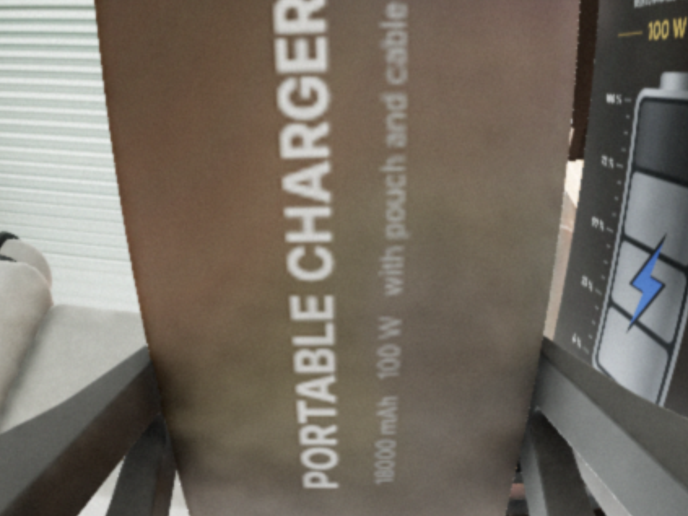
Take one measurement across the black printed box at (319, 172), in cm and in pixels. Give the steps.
Real span ≈ 6.1 cm
Opposite edges: (115, 172), (565, 172)
Span in the image = 565 − 115 = 450 px
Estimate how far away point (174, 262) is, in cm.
8.8
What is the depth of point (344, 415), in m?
0.10
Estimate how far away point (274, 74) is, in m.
0.08
